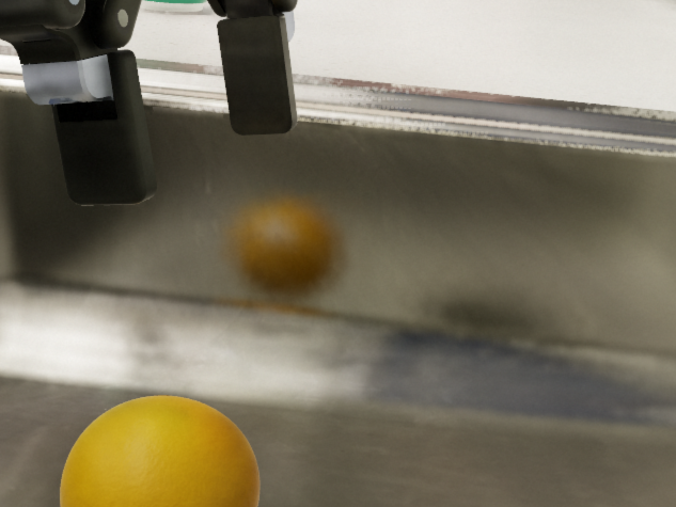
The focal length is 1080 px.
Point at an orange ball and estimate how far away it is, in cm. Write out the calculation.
Location: (150, 494)
Edges: (59, 491), (259, 491)
Apparent size = 259 - 59 = 200 px
Actual size ≈ 6.1 cm
Distance = focal length · actual size / apparent size = 1080 · 6.1 / 200 = 32.9 cm
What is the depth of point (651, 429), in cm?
46.9
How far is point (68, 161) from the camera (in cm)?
26.7
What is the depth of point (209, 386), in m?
0.468
